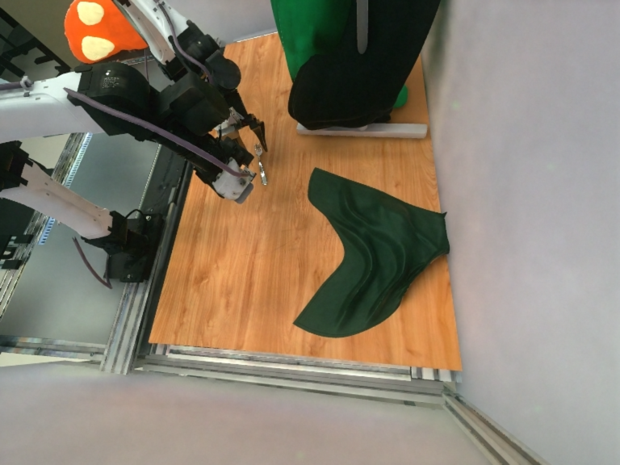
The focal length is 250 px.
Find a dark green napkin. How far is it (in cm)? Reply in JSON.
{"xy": [384, 260], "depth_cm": 55.8}
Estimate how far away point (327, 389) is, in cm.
53.4
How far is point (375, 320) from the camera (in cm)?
52.0
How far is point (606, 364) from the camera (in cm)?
17.1
